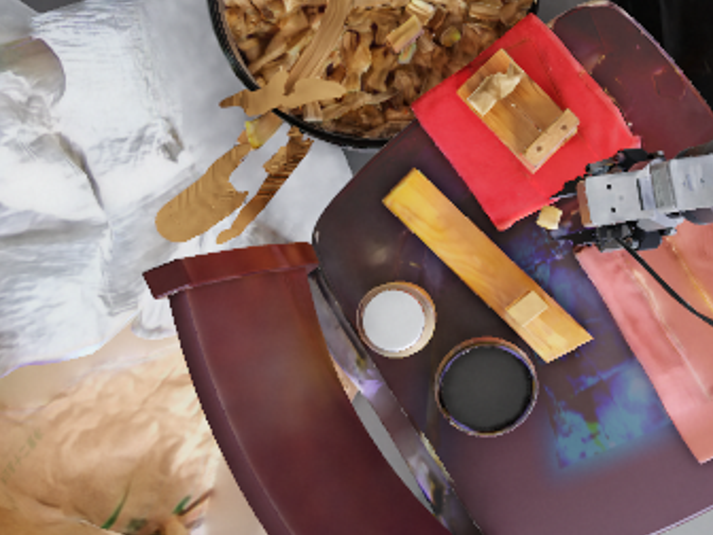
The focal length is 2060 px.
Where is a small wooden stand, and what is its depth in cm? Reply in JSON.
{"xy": [548, 130], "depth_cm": 188.9}
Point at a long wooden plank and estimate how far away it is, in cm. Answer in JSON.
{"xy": [531, 323], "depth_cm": 195.4}
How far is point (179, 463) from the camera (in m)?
2.331
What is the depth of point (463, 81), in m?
1.968
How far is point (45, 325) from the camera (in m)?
2.175
